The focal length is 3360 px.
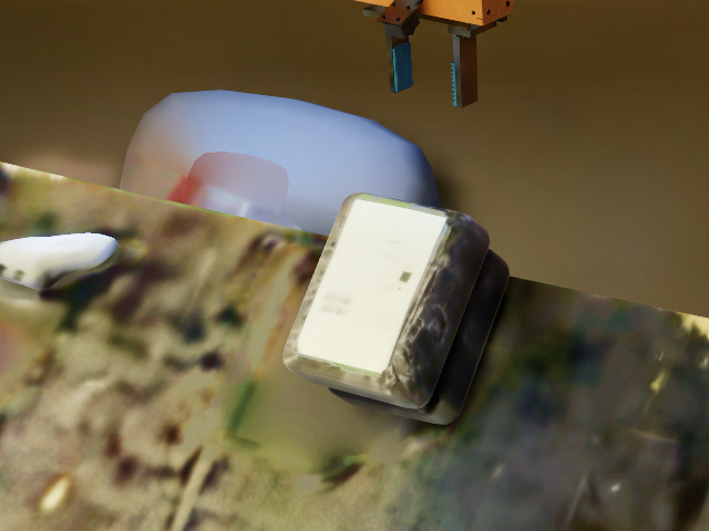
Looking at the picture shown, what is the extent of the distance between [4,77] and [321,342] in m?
1.695

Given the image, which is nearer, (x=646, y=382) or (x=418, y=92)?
(x=646, y=382)

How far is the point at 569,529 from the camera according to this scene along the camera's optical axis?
2936mm

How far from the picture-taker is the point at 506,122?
412.9 centimetres

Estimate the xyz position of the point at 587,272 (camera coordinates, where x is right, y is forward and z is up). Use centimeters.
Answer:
(27.6, 397.8, -0.9)

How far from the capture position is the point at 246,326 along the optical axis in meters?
3.220

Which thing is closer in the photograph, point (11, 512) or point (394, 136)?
point (11, 512)

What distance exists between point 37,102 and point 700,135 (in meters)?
1.041

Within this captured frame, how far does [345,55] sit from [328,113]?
0.194 metres

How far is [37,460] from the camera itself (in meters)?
3.297

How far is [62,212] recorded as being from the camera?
340.7 centimetres

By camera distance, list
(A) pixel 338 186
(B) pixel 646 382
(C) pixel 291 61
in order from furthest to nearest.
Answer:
1. (C) pixel 291 61
2. (A) pixel 338 186
3. (B) pixel 646 382

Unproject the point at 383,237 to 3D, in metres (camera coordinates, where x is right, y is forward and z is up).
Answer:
(0.027, 3.035, 0.026)

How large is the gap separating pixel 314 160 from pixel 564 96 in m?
0.316

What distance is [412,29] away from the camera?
9.591ft

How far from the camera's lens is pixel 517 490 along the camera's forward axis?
117.36 inches

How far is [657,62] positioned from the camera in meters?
4.042
